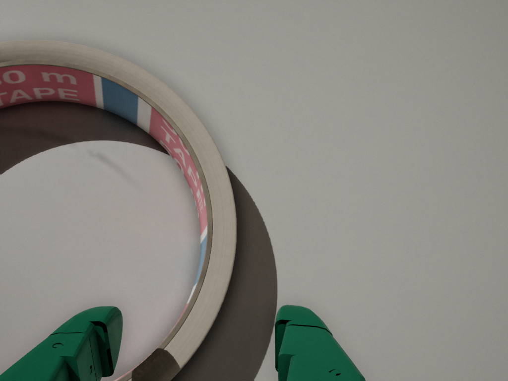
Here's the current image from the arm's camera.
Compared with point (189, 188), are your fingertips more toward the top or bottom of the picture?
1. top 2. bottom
2.

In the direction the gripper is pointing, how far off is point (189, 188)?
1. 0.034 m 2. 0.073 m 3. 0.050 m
3.

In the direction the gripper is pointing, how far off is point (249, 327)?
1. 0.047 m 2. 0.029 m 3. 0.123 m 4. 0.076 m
2.

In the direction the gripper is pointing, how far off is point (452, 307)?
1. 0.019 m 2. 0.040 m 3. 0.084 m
2.

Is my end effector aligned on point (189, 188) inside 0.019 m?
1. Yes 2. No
1.

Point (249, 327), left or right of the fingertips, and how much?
Right: 0.011 m

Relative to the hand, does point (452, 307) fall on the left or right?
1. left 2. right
2.

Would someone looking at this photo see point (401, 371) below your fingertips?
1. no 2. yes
2.

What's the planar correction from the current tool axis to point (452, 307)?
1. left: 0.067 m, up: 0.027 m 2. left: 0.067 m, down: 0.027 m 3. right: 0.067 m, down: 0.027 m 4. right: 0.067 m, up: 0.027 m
3.

